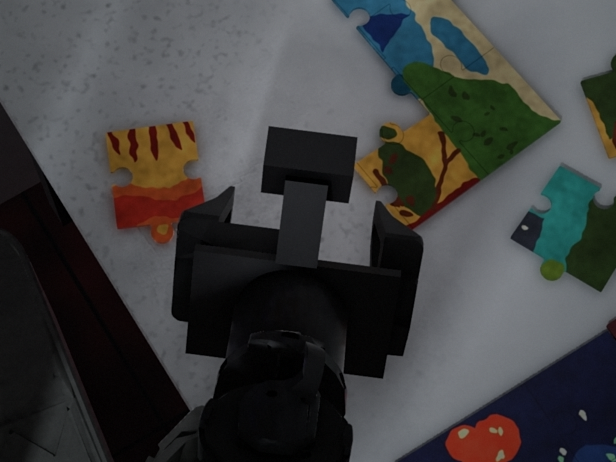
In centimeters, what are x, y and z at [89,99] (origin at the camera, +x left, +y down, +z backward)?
(12.9, -7.8, -98.5)

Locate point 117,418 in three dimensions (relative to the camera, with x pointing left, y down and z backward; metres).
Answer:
(0.193, 0.190, -1.679)

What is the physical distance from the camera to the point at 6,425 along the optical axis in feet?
4.649

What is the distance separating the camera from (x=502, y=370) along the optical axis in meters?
0.929

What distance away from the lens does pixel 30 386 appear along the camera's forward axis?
1.430 metres

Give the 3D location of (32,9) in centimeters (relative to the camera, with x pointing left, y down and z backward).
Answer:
(16.7, -13.4, -100.5)

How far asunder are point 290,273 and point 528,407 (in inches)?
7.31

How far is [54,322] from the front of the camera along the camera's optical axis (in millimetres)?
1451

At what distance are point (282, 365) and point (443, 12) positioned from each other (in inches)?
12.54

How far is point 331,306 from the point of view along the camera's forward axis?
31.70 inches

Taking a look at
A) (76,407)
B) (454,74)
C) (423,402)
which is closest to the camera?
(423,402)

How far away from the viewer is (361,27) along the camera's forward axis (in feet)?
3.278

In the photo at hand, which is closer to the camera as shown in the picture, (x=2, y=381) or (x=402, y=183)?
(x=402, y=183)

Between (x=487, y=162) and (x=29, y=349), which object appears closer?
(x=487, y=162)

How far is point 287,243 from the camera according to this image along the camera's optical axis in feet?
2.581

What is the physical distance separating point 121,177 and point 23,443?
1.670 feet

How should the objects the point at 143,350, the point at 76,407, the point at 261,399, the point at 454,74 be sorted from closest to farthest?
the point at 261,399 < the point at 454,74 < the point at 76,407 < the point at 143,350

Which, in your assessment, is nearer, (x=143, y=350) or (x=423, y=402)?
(x=423, y=402)

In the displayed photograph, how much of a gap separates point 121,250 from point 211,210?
0.122 meters

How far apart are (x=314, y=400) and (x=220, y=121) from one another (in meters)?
0.296

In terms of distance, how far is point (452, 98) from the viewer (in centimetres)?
98.3

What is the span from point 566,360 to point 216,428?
0.286 metres

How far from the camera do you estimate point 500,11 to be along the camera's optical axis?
3.303ft
